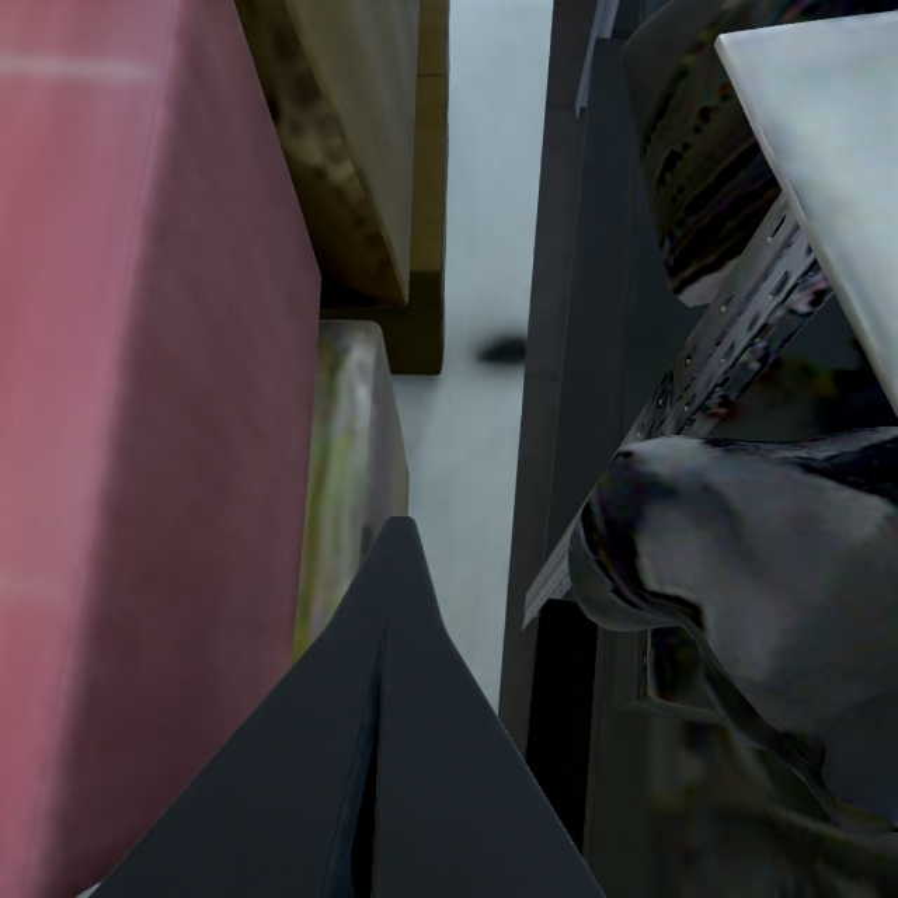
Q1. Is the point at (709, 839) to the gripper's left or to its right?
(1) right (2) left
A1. 1

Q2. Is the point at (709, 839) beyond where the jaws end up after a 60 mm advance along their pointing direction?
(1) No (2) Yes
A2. 2

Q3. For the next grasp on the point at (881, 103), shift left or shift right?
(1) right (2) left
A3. 1

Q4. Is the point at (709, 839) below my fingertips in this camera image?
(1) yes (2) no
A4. 1

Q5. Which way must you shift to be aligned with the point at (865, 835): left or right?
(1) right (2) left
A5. 1

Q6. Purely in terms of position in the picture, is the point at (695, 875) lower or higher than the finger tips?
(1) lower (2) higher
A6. 1

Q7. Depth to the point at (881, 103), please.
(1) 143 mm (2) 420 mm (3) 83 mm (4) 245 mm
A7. 1

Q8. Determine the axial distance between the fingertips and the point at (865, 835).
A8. 20 mm

